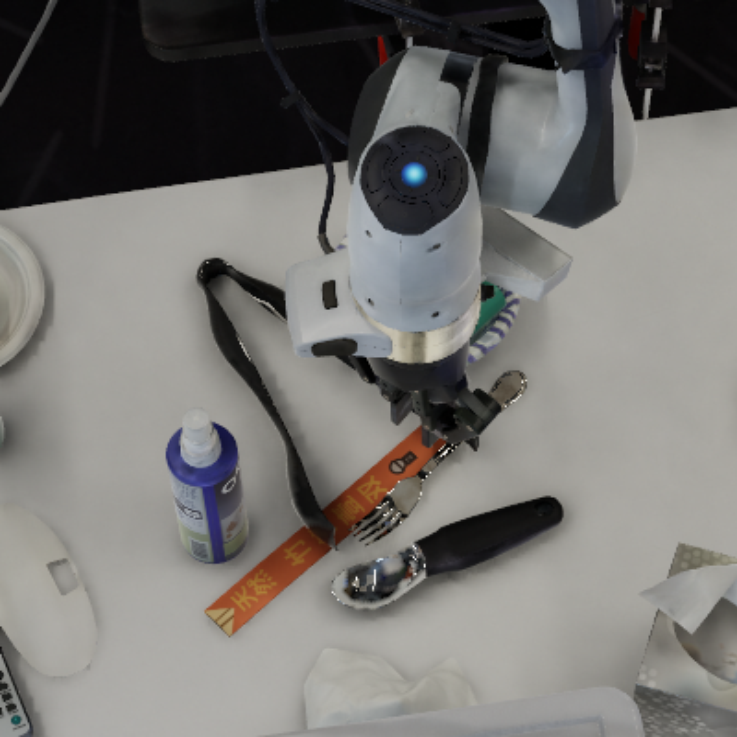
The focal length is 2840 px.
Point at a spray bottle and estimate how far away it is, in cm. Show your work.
Pixel: (220, 494)
Edges: (171, 491), (241, 479)
Span in the image = √((241 - 171)² + (491 - 479)²) = 71 px
True span ≈ 5.0 cm
Distance from the camera = focal length × true span / span in the image = 2840 × 5.0 / 71 = 200.0 cm
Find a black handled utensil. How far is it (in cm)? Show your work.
Pixel: (527, 520)
Edges: (337, 599), (560, 502)
Span in the image = √((560 - 337)² + (599 - 502)²) = 243 px
True span ≈ 18.1 cm
Distance from the camera = focal length × true span / span in the image = 2840 × 18.1 / 243 = 211.5 cm
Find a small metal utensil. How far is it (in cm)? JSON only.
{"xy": [398, 494], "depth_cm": 213.7}
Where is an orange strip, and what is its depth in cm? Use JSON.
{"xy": [277, 573], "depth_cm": 210.1}
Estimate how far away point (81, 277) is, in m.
2.223
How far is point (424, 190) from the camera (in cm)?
177.6
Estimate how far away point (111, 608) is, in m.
2.088
